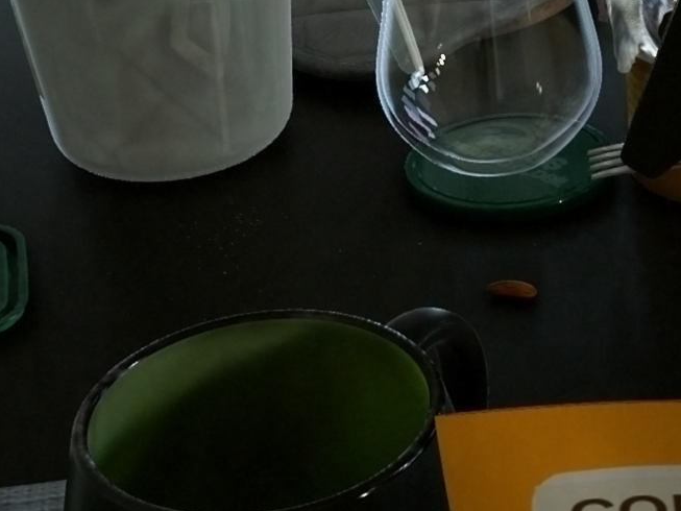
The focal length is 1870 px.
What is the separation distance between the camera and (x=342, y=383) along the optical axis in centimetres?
48.5

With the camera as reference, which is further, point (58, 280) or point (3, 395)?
point (58, 280)

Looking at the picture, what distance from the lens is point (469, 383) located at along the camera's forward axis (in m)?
0.505

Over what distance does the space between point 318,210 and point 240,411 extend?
0.900 ft

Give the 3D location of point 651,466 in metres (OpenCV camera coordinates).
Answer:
(0.048, 0.032, 0.286)

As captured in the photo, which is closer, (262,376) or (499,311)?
(262,376)

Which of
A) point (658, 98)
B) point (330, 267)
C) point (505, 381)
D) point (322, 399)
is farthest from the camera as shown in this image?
point (330, 267)

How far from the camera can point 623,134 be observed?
0.793 m

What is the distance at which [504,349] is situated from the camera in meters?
0.655

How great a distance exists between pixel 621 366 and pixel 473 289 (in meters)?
0.077

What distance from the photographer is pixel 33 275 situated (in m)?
0.739

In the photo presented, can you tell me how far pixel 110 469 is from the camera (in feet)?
1.548

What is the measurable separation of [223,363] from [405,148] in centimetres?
33.4

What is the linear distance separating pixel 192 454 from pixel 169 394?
0.024 meters

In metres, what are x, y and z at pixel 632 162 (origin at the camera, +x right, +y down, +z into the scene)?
(0.073, -0.023, 0.467)

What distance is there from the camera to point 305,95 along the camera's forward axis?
86.2cm

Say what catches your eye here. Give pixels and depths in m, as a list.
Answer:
- translucent jug (142, 101): 0.762 m
- wine glass (510, 64): 0.706 m

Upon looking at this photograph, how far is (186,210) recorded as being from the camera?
774 millimetres
